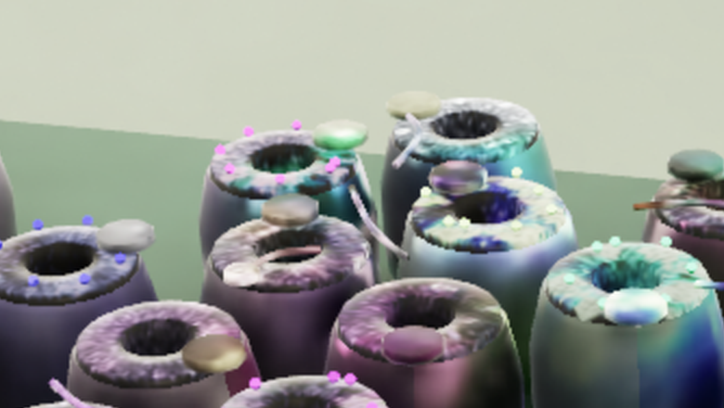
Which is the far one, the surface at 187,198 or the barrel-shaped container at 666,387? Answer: surface at 187,198
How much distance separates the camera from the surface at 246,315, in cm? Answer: 78.0
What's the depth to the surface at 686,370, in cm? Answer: 75.5
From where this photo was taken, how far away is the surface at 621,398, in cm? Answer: 75.4
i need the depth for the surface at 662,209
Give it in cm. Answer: 80.3
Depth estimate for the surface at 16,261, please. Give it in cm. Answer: 79.6
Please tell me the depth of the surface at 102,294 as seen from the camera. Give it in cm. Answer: 78.1
